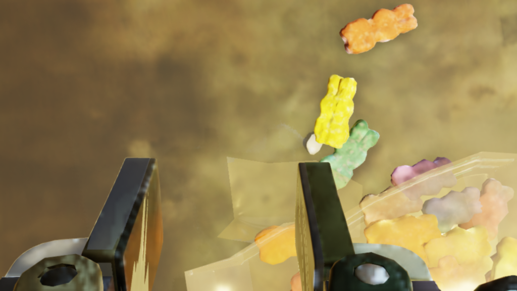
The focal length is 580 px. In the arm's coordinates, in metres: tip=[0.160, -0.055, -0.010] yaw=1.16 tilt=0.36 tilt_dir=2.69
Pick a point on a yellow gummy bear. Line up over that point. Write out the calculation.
Yellow gummy bear: at (334, 106)
Spot straight below the gripper: (238, 166)
Offset right in the image: about 0.037 m
Offset up in the image: about 0.022 m
Image right, in the arm's axes = (cos(yaw), sin(yaw)) = (cos(1.16), sin(1.16)) = (0.399, 0.917)
Image up, in the arm's axes = (-sin(yaw), cos(yaw)) = (-0.917, 0.399)
Move = offset right * image right + offset up * image up = 0.037 * (0.399, 0.917) + 0.022 * (-0.917, 0.399) = (-0.005, 0.043) m
New position = tip + move = (0.160, -0.055) + (-0.005, 0.043) = (0.155, -0.012) m
Length of the move = sqrt((-0.005)^2 + 0.043^2) = 0.043 m
Lined up before the move (within 0.02 m)? 0.043 >= 0.02, so no
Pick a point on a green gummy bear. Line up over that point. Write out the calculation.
Green gummy bear: at (358, 145)
Spot straight below the gripper: (238, 166)
Offset right in the image: about 0.046 m
Offset up in the image: about 0.006 m
Image right, in the arm's axes = (cos(yaw), sin(yaw)) = (cos(1.16), sin(1.16)) = (0.399, 0.917)
Image up, in the arm's axes = (-sin(yaw), cos(yaw)) = (-0.917, 0.399)
Move = offset right * image right + offset up * image up = 0.046 * (0.399, 0.917) + 0.006 * (-0.917, 0.399) = (0.013, 0.045) m
New position = tip + move = (0.160, -0.055) + (0.013, 0.045) = (0.173, -0.010) m
Length of the move = sqrt(0.013^2 + 0.045^2) = 0.047 m
Lined up before the move (within 0.02 m)? 0.047 >= 0.02, so no
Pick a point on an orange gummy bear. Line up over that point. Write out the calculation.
Orange gummy bear: at (381, 29)
Spot straight below the gripper: (238, 166)
Offset right in the image: about 0.055 m
Offset up in the image: about 0.051 m
Image right, in the arm's axes = (cos(yaw), sin(yaw)) = (cos(1.16), sin(1.16)) = (0.399, 0.917)
Image up, in the arm's axes = (-sin(yaw), cos(yaw)) = (-0.917, 0.399)
Move = offset right * image right + offset up * image up = 0.055 * (0.399, 0.917) + 0.051 * (-0.917, 0.399) = (-0.025, 0.071) m
New position = tip + move = (0.160, -0.055) + (-0.025, 0.071) = (0.135, 0.016) m
Length of the move = sqrt((-0.025)^2 + 0.071^2) = 0.075 m
Lined up before the move (within 0.02 m)? 0.075 >= 0.02, so no
